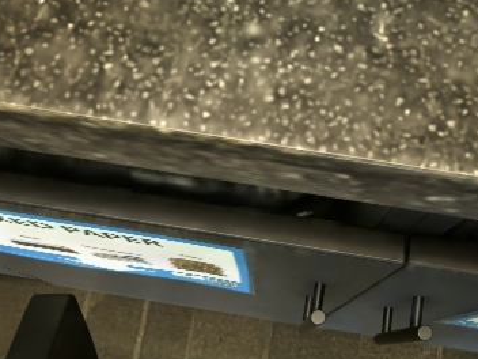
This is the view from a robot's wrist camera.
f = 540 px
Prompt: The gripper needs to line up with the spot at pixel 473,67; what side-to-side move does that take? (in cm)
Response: right by 4.7 centimeters

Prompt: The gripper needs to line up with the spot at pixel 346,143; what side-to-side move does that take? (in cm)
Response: right by 1.1 centimeters

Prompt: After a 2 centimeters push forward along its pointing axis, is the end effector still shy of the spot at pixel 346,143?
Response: yes

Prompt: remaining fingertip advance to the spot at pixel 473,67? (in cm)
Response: roughly 7.1 centimeters

